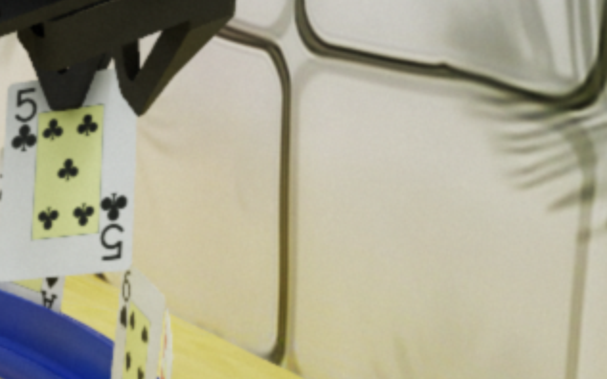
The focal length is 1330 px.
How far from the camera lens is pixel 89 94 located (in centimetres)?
56.3

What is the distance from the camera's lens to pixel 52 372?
0.69m

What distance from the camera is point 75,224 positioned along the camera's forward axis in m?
0.55

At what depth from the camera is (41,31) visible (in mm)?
396

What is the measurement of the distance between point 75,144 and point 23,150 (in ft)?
0.08

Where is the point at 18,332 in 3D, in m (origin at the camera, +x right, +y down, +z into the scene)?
(-0.154, 0.077, 0.722)

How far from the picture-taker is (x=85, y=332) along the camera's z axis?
0.68 meters

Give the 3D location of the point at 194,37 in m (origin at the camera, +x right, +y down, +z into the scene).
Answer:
(-0.036, -0.050, 0.439)

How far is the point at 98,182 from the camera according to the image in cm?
55.0

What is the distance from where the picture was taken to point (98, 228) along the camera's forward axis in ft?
1.78

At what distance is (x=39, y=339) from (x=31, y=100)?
184 millimetres

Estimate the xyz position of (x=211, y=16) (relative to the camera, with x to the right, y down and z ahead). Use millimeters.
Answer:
(-30, -56, 431)

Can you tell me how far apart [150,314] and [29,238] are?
2.73 inches

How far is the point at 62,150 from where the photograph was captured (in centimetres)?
56.1

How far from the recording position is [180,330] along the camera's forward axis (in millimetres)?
809
